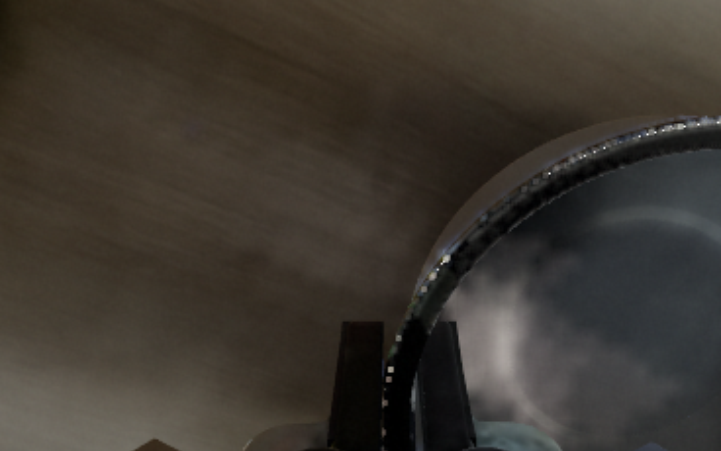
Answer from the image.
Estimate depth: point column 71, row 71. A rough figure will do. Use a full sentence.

From where the picture was taken, point column 71, row 71 is about 16 cm away.

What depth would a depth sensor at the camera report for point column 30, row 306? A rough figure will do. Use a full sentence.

Judging by eye, point column 30, row 306 is 17 cm from the camera.

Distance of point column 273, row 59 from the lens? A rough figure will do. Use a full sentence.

From the viewpoint of this photo, point column 273, row 59 is 15 cm away.

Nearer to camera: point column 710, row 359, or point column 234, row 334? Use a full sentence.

The nearer to the camera, of point column 710, row 359 and point column 234, row 334, is point column 710, row 359.

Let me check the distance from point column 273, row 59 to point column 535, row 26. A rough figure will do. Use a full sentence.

The actual distance between point column 273, row 59 and point column 535, row 26 is close to 6 cm.

